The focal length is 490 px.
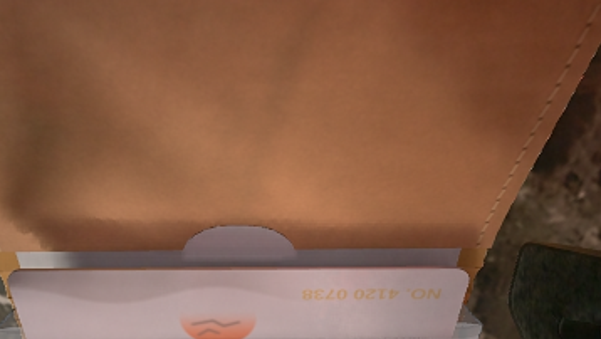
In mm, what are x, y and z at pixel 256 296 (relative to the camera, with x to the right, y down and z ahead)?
(-9, 24, 91)

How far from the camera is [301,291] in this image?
0.092 metres

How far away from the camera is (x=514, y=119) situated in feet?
0.271

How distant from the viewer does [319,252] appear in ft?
0.337

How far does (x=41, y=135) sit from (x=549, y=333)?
86 millimetres

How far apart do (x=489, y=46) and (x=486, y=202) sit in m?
0.034

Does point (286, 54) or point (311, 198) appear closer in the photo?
point (286, 54)

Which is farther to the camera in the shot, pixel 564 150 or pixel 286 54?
pixel 564 150

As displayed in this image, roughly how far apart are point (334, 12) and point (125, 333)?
0.235ft

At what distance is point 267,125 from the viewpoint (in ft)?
0.259

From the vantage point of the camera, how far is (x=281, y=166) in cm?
8.6

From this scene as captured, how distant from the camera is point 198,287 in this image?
0.292ft

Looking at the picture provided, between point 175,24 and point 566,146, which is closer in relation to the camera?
point 175,24

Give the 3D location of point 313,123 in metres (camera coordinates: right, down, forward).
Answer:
(0.002, -0.007, 0.079)

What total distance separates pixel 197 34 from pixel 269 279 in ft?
0.150

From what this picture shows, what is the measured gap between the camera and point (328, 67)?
73 mm

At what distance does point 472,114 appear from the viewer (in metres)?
0.081

